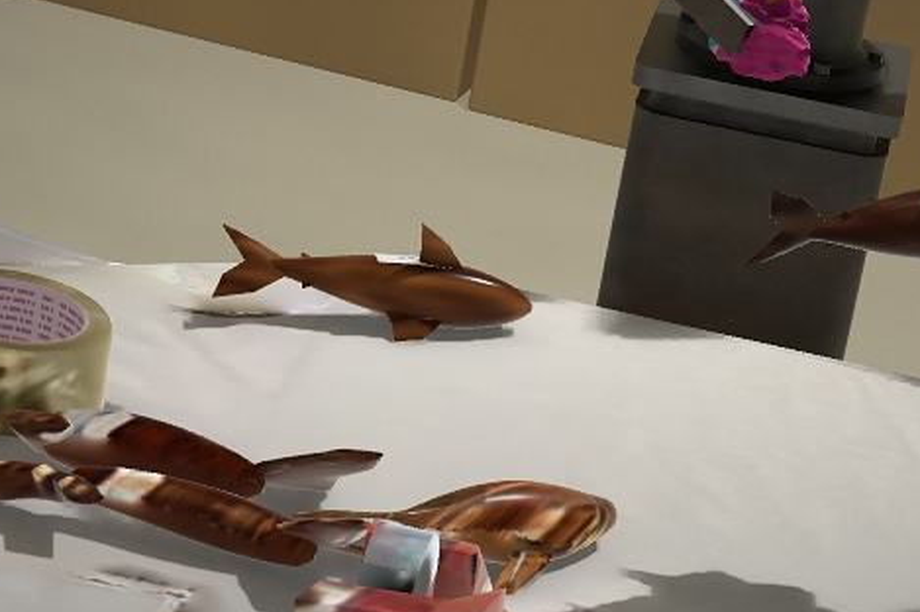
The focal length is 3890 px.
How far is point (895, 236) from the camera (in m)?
1.90
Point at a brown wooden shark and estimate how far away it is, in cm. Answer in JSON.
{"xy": [410, 279], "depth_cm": 217.3}
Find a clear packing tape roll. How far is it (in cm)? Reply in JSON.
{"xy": [44, 352], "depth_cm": 194.1}
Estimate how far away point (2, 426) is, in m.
1.95
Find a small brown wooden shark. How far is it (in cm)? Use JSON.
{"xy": [571, 524], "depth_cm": 190.6}
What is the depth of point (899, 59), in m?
2.51
